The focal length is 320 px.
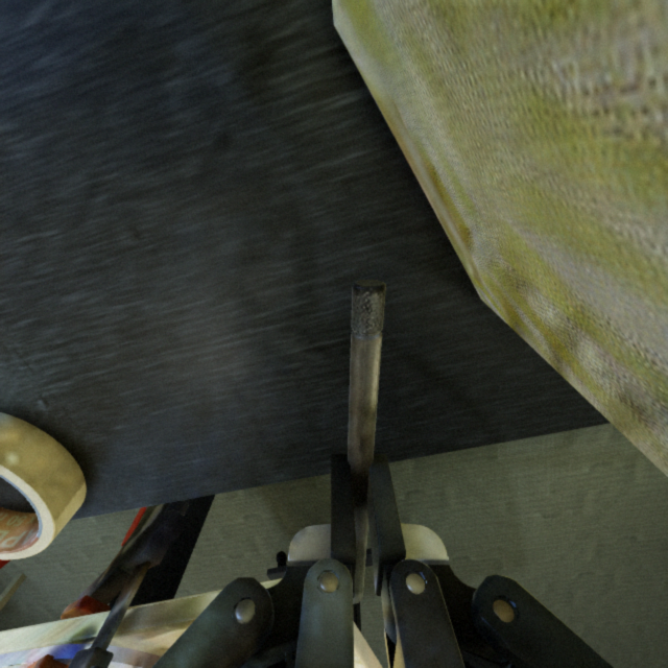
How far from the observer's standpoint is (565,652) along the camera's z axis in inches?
2.56

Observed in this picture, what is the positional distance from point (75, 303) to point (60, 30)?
0.098 m

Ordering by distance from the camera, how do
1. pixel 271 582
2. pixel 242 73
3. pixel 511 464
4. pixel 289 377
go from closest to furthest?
pixel 242 73
pixel 289 377
pixel 271 582
pixel 511 464

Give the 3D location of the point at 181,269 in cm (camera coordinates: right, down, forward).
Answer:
(-6.6, -2.8, 13.8)

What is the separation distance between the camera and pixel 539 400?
6.37 inches

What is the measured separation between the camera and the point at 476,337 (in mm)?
148

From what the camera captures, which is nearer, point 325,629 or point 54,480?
point 325,629

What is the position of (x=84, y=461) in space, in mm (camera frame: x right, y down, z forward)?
(-147, 75, 188)

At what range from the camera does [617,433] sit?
42.66 inches

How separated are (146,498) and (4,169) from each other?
18.3cm

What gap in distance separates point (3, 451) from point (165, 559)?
43.1 centimetres

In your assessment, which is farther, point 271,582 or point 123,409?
point 271,582

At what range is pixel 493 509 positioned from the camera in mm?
1259

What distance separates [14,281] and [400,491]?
1313 mm

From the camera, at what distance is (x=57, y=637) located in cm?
27.5

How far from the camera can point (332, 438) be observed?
176mm

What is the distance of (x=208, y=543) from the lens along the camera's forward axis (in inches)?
54.93
